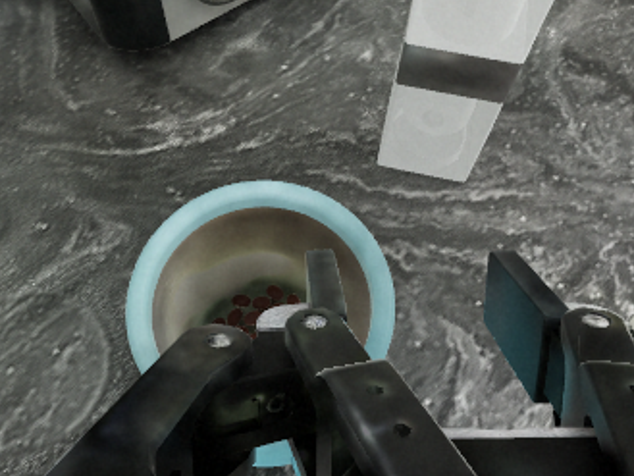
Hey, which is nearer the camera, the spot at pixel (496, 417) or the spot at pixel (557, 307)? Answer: spot at pixel (557, 307)
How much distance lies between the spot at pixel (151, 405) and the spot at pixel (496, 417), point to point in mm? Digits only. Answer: 205
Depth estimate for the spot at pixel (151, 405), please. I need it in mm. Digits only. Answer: 99
